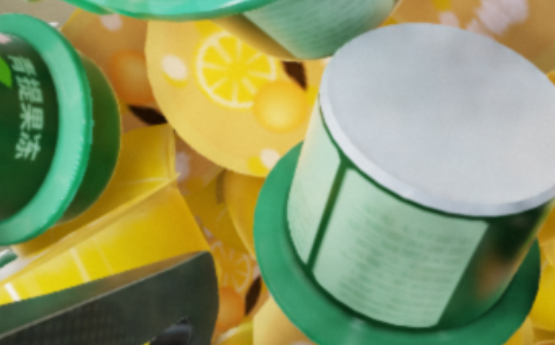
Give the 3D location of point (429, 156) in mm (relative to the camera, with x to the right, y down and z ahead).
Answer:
(20, -2, 58)

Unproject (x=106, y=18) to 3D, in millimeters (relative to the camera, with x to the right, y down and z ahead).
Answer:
(-47, -44, 148)

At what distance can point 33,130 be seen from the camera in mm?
116

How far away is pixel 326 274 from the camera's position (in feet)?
0.246

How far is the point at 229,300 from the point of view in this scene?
0.184 metres

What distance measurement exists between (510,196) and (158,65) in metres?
0.108

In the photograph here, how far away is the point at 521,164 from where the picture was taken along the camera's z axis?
5.7cm

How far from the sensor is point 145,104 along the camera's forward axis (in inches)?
6.23

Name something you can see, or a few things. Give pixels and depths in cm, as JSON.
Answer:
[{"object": "green jelly cup", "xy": [434, 248], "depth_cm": 5.8}]

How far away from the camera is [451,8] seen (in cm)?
9.4

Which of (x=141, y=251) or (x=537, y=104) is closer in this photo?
(x=537, y=104)

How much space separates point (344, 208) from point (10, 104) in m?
0.084

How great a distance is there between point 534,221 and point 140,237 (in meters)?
0.096

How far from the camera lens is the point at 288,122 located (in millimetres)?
142

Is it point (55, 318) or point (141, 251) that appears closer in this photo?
point (55, 318)

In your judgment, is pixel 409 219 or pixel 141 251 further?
pixel 141 251

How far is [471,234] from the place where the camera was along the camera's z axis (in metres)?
0.055

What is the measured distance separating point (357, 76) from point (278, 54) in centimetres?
2.1
